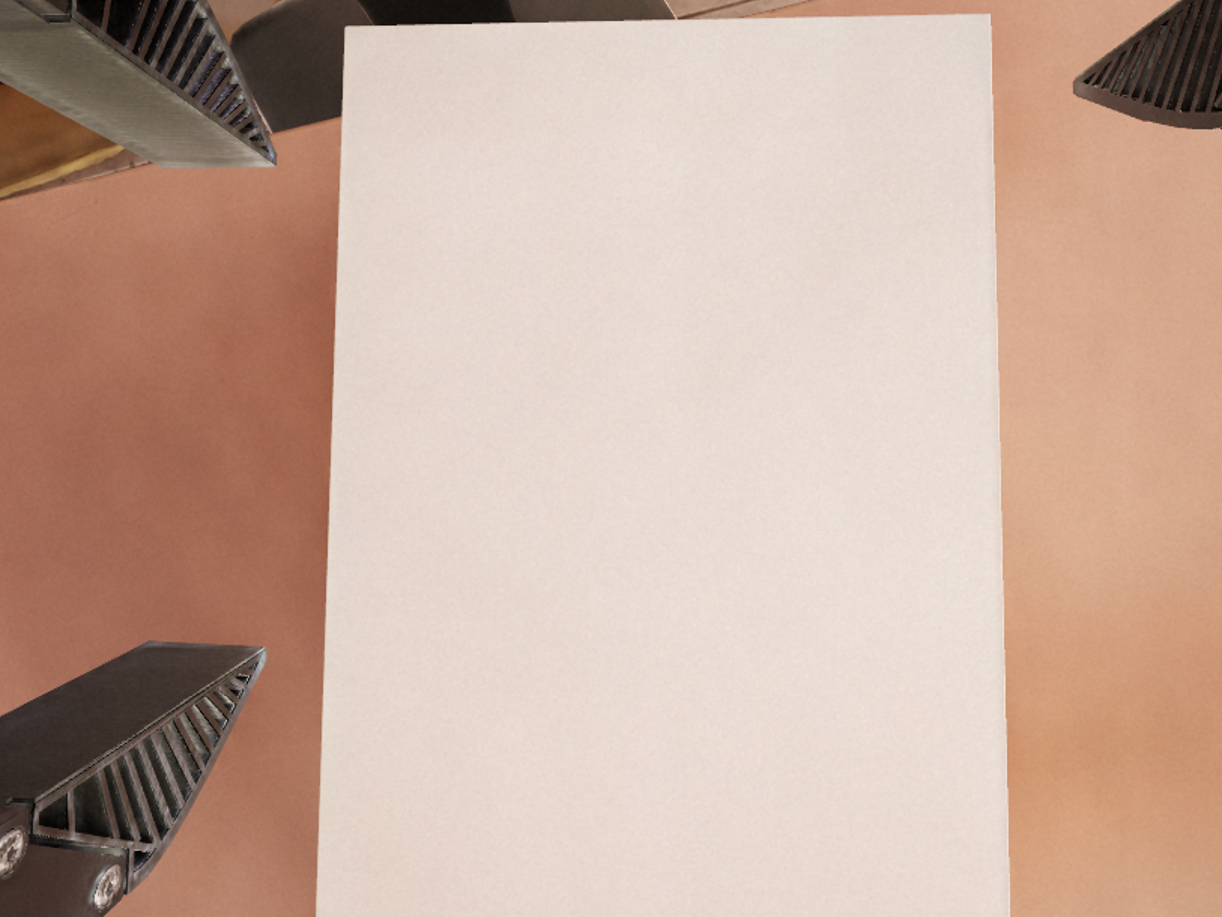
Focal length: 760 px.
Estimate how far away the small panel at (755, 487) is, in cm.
16.6
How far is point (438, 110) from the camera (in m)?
0.175
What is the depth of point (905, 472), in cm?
16.4
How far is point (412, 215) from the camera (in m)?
0.174
